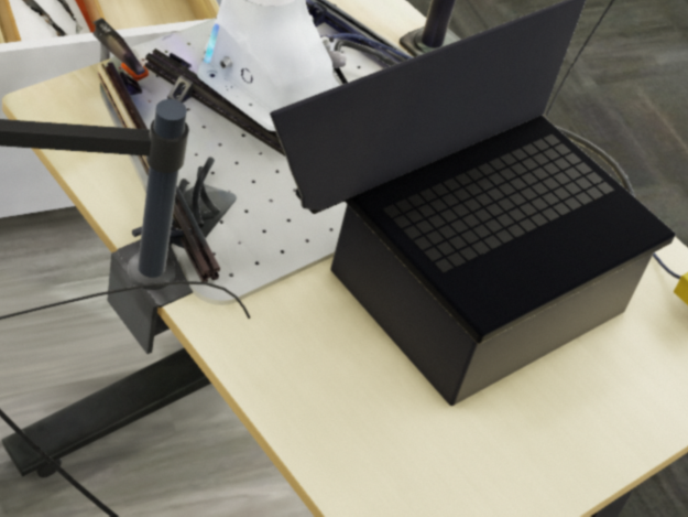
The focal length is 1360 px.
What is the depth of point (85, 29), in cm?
227.2
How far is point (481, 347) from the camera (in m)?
1.535
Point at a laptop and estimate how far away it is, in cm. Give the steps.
Location: (401, 148)
Edges: (425, 52), (526, 319)
Size in pixels = √((526 - 425)² + (319 - 52)²) = 285 px
Real size ≈ 31.8 cm
Distance = focal length · real size / size in pixels = 1360 · 31.8 / 285 = 151.7 cm
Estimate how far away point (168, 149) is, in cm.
152.8
